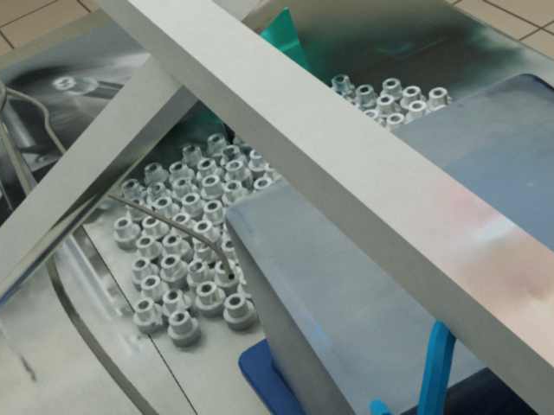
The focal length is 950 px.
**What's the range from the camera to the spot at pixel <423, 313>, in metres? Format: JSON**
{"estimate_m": 0.526}

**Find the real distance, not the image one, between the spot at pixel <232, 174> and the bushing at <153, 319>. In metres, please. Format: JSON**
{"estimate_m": 0.201}

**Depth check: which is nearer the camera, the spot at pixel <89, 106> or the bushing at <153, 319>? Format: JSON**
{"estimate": "bushing at <153, 319>"}

